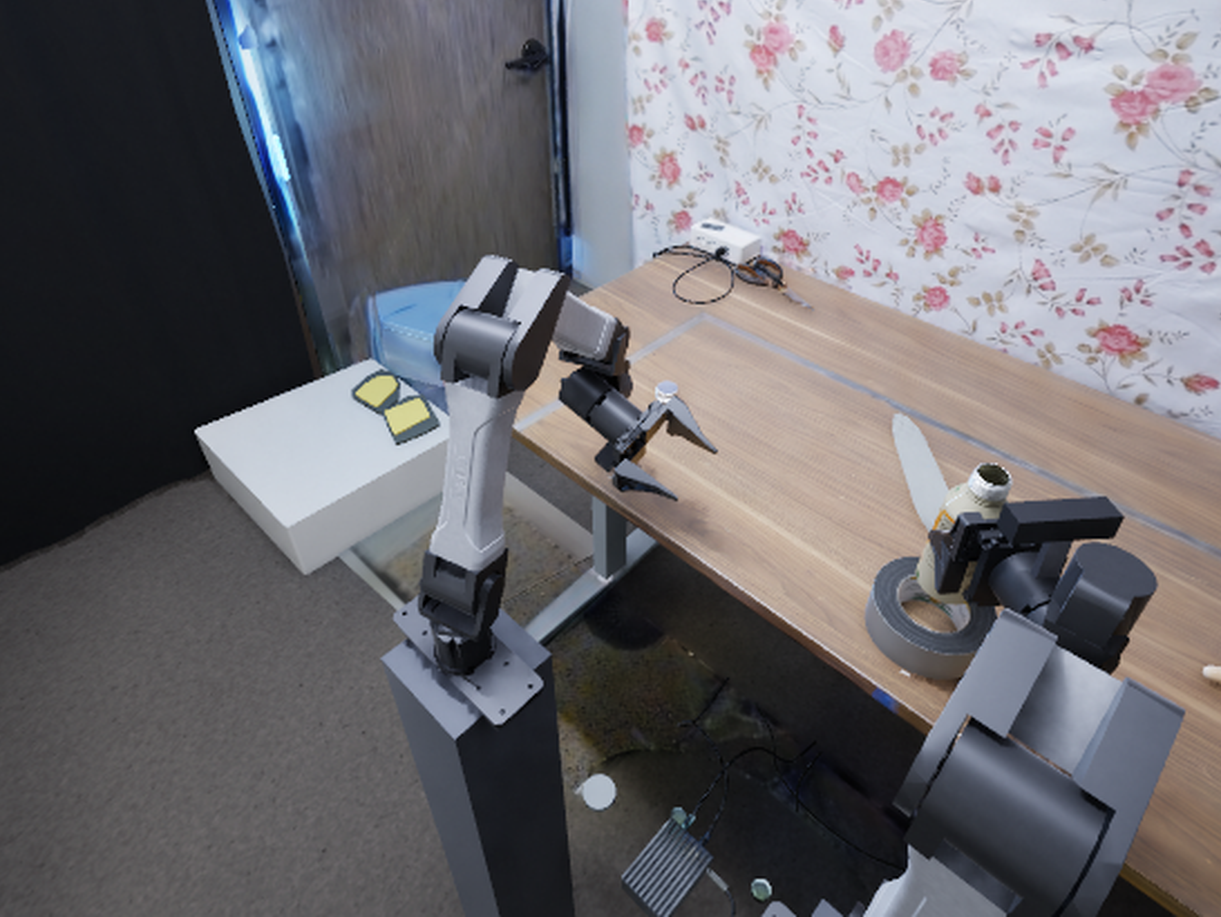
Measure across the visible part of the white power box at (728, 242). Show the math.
Actual span ≈ 15.7 cm
Endpoints: (691, 228), (760, 254)
Span in pixels = √((760 − 691)² + (254 − 228)²) = 74 px
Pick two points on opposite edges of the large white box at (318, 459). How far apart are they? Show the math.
Actual span ≈ 58.6 cm
Endpoints: (242, 507), (423, 395)
Span in pixels = √((423 − 242)² + (507 − 395)²) = 213 px
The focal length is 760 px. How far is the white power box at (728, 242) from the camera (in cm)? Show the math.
Depth = focal length × actual span ÷ span in pixels = 760 × 15.7 ÷ 74 = 161.2 cm
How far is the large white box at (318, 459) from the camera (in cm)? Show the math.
Depth = focal length × actual span ÷ span in pixels = 760 × 58.6 ÷ 213 = 209.1 cm
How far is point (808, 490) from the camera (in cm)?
109.3
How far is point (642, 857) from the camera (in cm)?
118.6
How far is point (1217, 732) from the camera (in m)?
0.81
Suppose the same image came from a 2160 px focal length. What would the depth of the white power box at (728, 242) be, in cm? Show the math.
Depth = focal length × actual span ÷ span in pixels = 2160 × 15.7 ÷ 74 = 458.3 cm
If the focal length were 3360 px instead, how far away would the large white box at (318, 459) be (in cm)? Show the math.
Depth = focal length × actual span ÷ span in pixels = 3360 × 58.6 ÷ 213 = 924.4 cm
